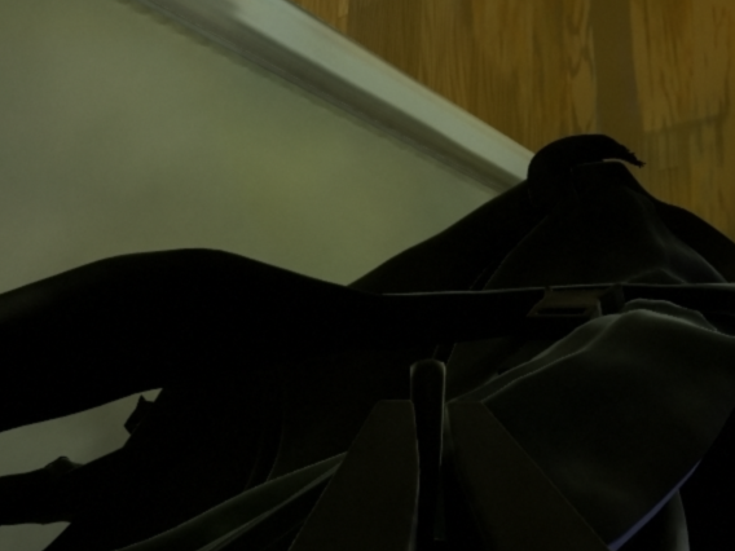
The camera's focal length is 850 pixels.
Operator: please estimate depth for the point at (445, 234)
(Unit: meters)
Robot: 0.479
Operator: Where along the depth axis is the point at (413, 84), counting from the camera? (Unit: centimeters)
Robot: 95.9
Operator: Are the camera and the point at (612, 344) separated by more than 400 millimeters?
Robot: No
